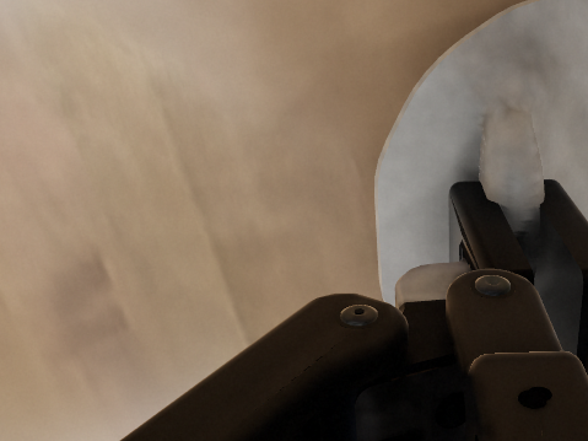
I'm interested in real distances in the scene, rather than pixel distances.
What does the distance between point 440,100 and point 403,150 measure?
0.44 inches

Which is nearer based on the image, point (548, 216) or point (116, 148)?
point (548, 216)

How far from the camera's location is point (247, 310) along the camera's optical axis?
9.36 inches

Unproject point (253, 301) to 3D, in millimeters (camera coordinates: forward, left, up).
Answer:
(237, 10, -20)

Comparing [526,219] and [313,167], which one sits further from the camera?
[313,167]

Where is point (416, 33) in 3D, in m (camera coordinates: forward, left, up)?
(0.208, -0.027, 0.042)

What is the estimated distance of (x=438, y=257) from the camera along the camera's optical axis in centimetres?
17.2

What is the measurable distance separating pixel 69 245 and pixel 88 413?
1.95 inches

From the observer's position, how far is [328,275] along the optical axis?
0.234 meters

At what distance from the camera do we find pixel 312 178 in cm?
22.2

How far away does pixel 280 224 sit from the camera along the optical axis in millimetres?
228

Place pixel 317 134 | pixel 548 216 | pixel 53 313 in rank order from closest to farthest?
pixel 548 216, pixel 317 134, pixel 53 313

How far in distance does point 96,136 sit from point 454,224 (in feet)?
0.318

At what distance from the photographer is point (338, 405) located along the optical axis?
0.384 ft

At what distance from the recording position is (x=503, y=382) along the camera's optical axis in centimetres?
9.5

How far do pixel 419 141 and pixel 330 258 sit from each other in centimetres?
7.2

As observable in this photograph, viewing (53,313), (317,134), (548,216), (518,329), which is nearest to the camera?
(518,329)

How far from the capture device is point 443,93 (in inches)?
6.34

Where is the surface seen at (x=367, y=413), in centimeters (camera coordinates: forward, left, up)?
(11.5, -0.9, -2.4)

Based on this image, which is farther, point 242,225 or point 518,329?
point 242,225

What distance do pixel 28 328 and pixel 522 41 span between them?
0.144m

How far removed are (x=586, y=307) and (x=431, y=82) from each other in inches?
1.98

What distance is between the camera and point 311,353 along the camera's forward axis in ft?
0.361
